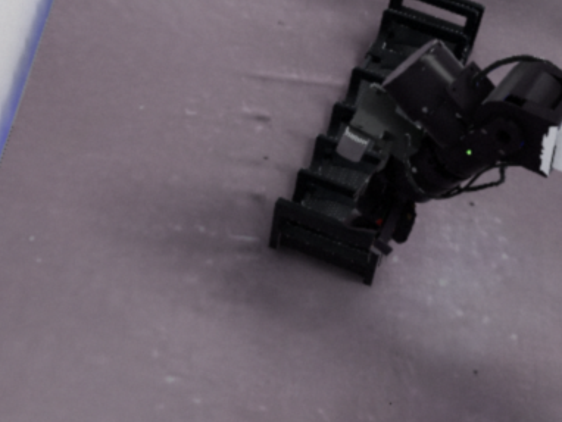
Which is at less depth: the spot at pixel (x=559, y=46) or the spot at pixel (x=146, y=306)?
spot at pixel (x=146, y=306)
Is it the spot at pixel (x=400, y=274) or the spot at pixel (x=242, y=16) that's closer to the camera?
spot at pixel (x=400, y=274)
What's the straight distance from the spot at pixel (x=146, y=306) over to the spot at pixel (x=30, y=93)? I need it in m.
0.32
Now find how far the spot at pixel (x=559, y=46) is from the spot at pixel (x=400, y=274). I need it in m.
0.44
